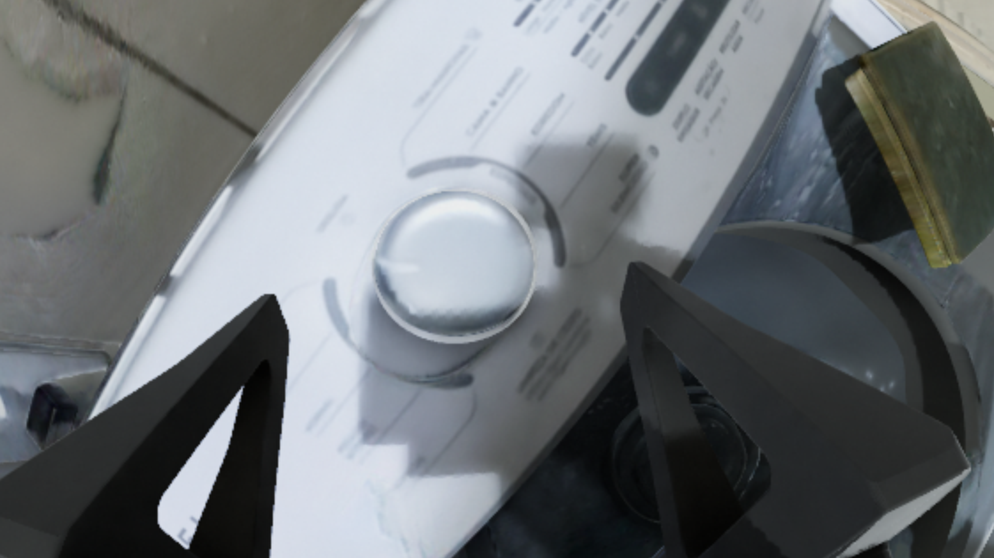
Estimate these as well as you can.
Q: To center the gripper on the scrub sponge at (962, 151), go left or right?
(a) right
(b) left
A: a
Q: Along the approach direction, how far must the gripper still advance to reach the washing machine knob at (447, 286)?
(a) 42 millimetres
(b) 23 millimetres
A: a
